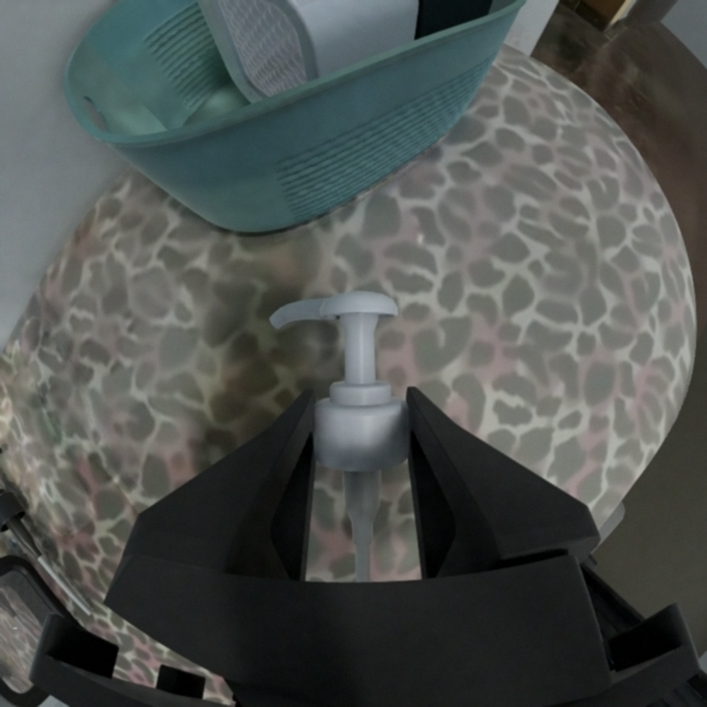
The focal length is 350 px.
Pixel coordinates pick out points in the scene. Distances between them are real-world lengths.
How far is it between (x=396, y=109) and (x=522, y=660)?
145 mm

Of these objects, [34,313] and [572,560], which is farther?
[34,313]

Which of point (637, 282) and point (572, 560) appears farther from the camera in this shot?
point (637, 282)

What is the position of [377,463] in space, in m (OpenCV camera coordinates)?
(0.007, 0.031, 0.096)

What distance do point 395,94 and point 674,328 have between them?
0.222m

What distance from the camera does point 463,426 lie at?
16.4 cm

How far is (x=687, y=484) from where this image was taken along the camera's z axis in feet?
2.576

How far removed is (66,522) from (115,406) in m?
0.104

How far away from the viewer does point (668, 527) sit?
0.783 metres

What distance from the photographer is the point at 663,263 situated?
16.6 centimetres

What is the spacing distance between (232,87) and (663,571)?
1.728 metres

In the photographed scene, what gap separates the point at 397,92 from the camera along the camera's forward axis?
92mm

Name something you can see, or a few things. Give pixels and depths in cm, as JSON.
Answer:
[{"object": "teal plastic basket", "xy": [251, 172], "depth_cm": 10.2}]

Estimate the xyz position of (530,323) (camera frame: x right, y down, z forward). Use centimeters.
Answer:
(9.2, -1.6, 16.6)

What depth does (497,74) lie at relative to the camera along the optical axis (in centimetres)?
17.6

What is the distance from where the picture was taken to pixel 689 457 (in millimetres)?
788

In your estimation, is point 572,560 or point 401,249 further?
point 401,249

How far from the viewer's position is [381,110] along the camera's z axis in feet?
0.321
